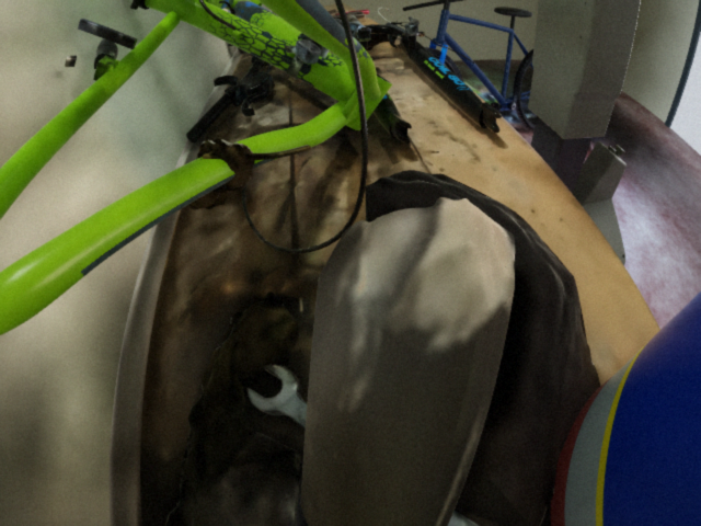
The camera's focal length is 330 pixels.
Question: Please tell me the depth of the grey-brown slab at x=397, y=439 as seen from the camera. Measure in meters. Digits only.
Answer: 0.104

Question: What's the camera's distance to the spanner at x=292, y=407, in meters? Digits only.
Answer: 0.186

Question: How far off is the dark bicycle component at x=250, y=89 from whoever took this picture, in meters? Digits only.
Answer: 0.472

Question: Check the photo: how much farther is point x=538, y=92 than point x=371, y=93, in meters? Digits only.
Answer: 0.319

Question: Point x=208, y=18 or point x=328, y=22: which one is farther away from the camera?
Answer: point x=208, y=18

Question: Which is further into the scene, point x=367, y=438 or point x=197, y=487?
Answer: point x=197, y=487

